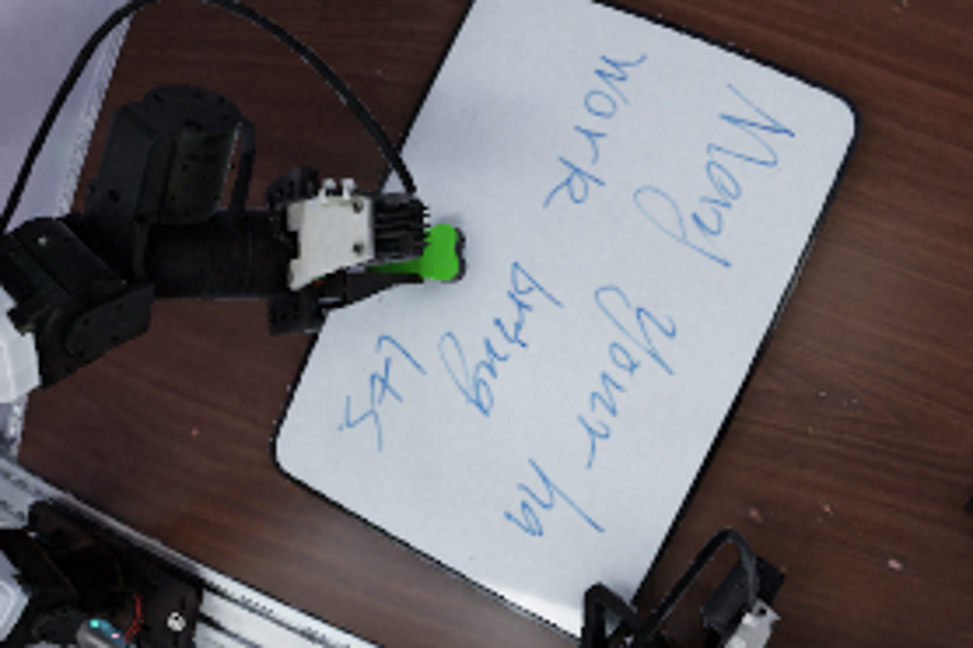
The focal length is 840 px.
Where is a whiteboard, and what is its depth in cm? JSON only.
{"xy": [544, 439], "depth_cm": 56.6}
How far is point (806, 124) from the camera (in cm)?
51.8
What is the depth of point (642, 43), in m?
0.542
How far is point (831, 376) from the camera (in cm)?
52.5
